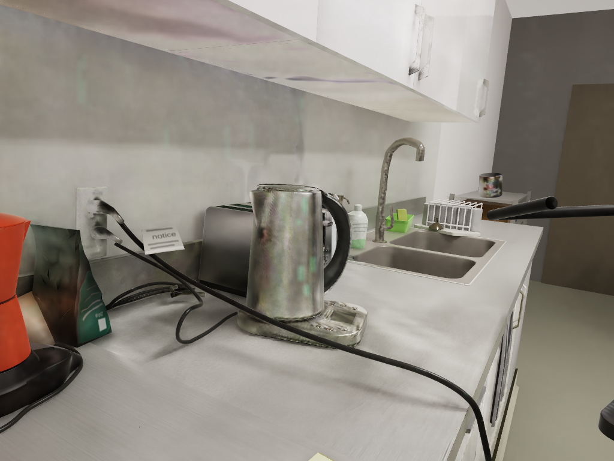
Input: Give me the direct distance from the black power cable at pixel 219,295 to the dish rack at pixel 454,233.
Output: Best guess: 1.403 meters.
Input: Estimate the camera's range to the black power cable at pixel 219,295.
Output: 0.689 meters from the camera.
Input: Estimate the depth separation of the spot at pixel 160,150 relative to the coffee bag at pixel 52,289.
Output: About 0.225 meters further away.
Input: Does the spot at pixel 288,131 lie farther from the camera than the spot at pixel 356,126?
Output: nope
Input: Find how much deeper the dish rack at pixel 454,233 is than the steel kettle at pixel 281,231 in this image.
Output: Around 1.133 meters, I think.
